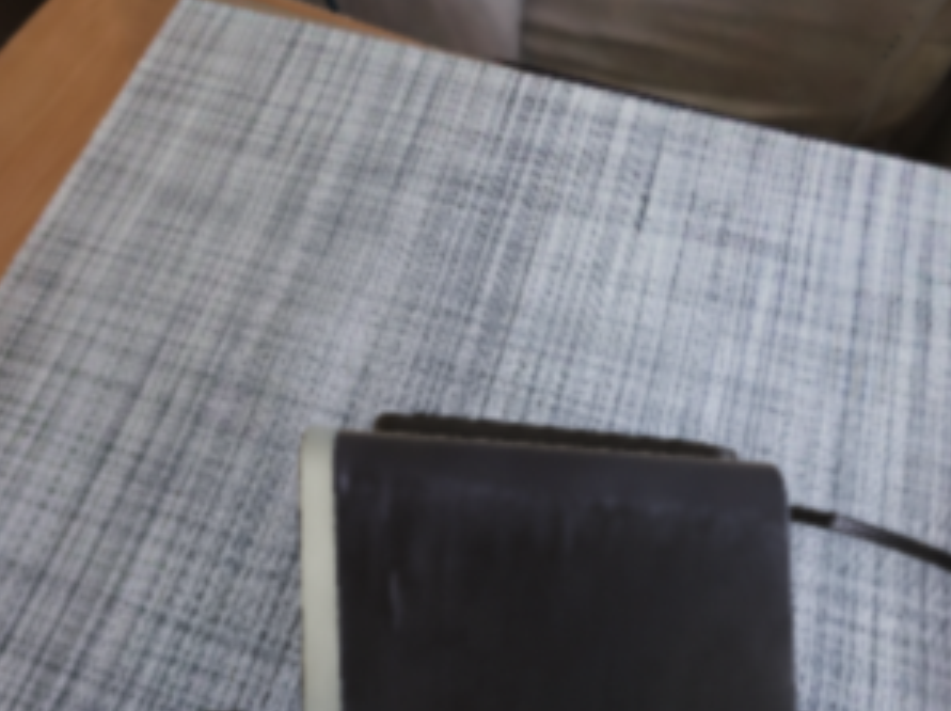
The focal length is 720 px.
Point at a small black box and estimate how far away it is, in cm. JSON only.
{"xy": [600, 661], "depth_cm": 10.7}
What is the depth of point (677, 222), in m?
0.25
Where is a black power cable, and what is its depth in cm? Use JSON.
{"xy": [805, 517], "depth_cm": 17.4}
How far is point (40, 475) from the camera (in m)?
0.22
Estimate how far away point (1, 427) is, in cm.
22.6
